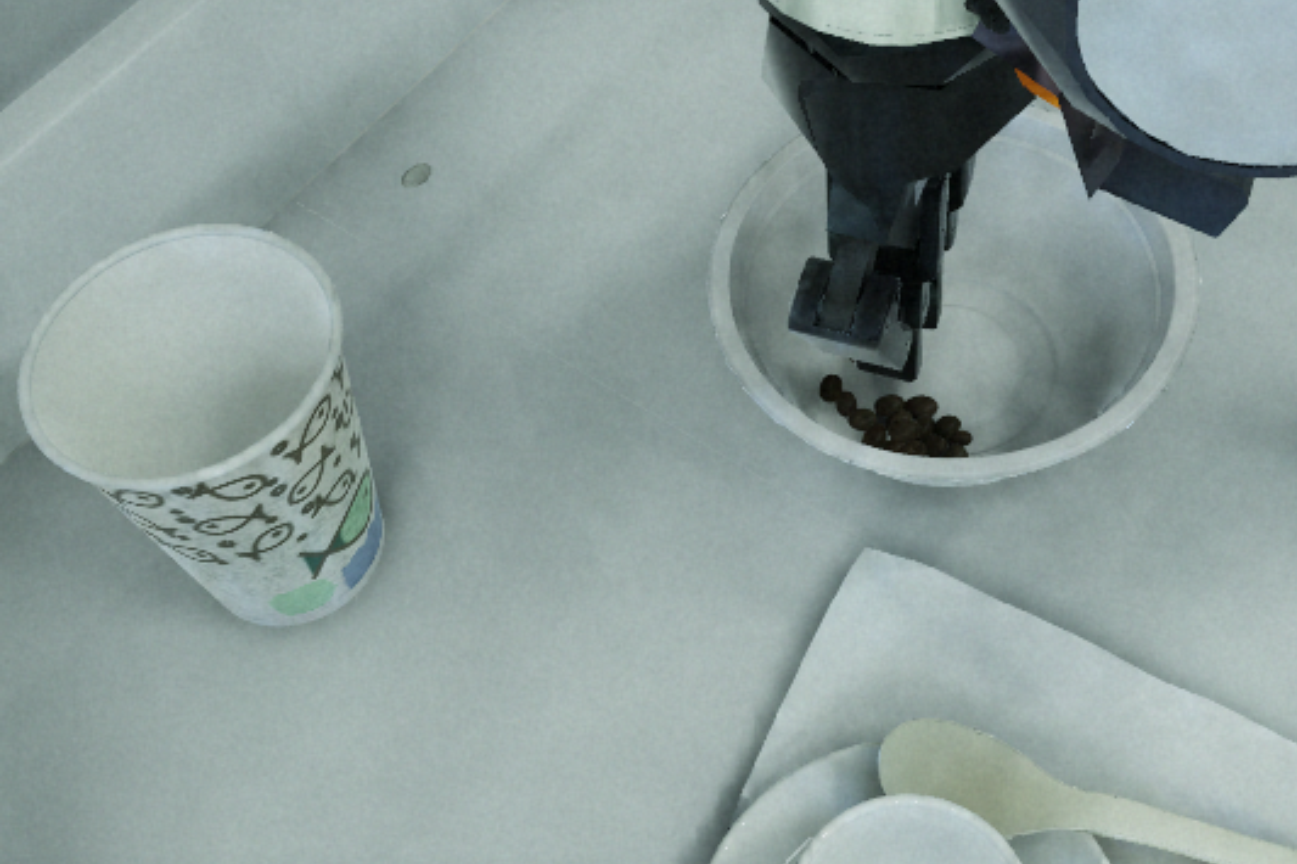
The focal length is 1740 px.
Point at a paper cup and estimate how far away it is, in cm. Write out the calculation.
Position in the image: (215, 329)
Edge pixels: (80, 273), (384, 528)
Size in the image = sqrt((384 - 80)^2 + (528 - 273)^2) = 397 px
Actual size: about 12.2 cm
Distance = focal length * actual size / size in the image = 1740 * 12.2 / 397 = 53.5 cm
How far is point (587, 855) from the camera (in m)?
0.507
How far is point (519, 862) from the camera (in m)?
0.507
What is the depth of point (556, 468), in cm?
58.3
